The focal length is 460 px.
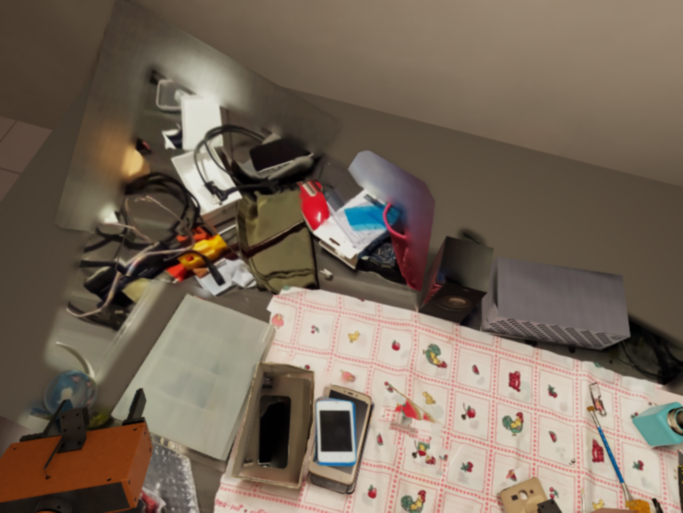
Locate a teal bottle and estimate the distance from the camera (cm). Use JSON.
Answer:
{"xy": [656, 426], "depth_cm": 78.9}

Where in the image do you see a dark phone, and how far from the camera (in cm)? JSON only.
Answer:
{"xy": [269, 448], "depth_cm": 78.5}

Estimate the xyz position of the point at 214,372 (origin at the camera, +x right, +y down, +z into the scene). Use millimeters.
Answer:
(-220, 201, 802)

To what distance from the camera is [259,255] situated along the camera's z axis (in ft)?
3.083

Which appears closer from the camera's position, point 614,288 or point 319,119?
point 614,288

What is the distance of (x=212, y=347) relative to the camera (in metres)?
0.821

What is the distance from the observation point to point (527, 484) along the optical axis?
0.771 metres

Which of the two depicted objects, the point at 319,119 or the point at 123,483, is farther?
the point at 319,119

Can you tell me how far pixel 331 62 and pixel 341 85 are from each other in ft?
0.247

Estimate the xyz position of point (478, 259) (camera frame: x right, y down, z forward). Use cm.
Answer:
(23.3, 0.5, 78.6)

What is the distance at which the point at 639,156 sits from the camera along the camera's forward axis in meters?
1.230

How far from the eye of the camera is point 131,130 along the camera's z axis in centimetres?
106.1

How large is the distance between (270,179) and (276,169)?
0.029 metres

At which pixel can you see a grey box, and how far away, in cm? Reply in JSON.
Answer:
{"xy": [577, 292], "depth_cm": 85.3}

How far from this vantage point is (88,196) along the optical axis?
98.5 cm

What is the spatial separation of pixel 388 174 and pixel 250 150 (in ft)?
1.045

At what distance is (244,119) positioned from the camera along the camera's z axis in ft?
3.574

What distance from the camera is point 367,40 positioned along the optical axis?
115.3cm

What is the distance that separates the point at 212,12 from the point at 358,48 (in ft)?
1.307

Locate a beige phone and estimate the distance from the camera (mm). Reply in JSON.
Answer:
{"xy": [360, 401], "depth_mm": 800}

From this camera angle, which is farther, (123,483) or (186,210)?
(186,210)
